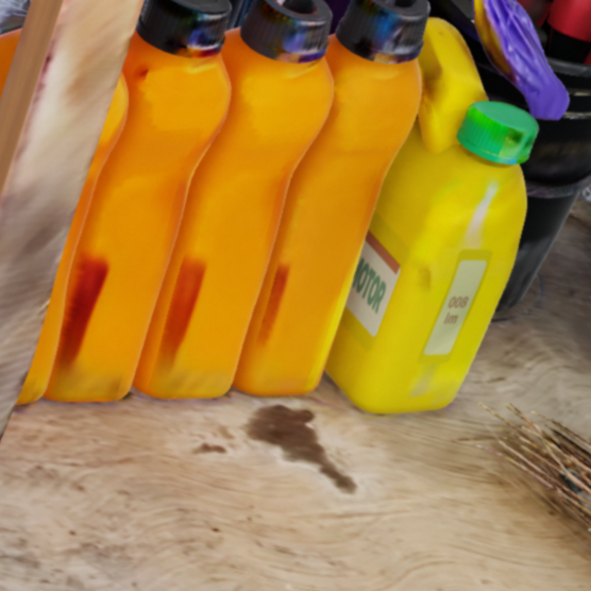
**Question:** Work out how far the spot at 326,485 is from the camera's viewpoint. Use meters. Return JSON.
**Answer:** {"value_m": 1.92}

**Question:** Quick one: depth of the spot at 469,88 (meters)? Return JSON.
**Answer:** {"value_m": 1.96}

**Question:** Between the spot at 41,147 and the spot at 541,459, what's the distance (meters)? Return JSON.
**Answer:** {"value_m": 0.39}

**Question:** The spot at 574,70 further away than the spot at 41,147? Return JSON.
**Answer:** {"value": true}

**Question:** How far is the spot at 469,88 away from the spot at 494,490 (meters)? Return JSON.
**Answer:** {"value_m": 0.21}

**Question:** How far is the spot at 494,490 from me, looking through this camera (meters)? Return JSON.
**Answer:** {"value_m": 1.97}

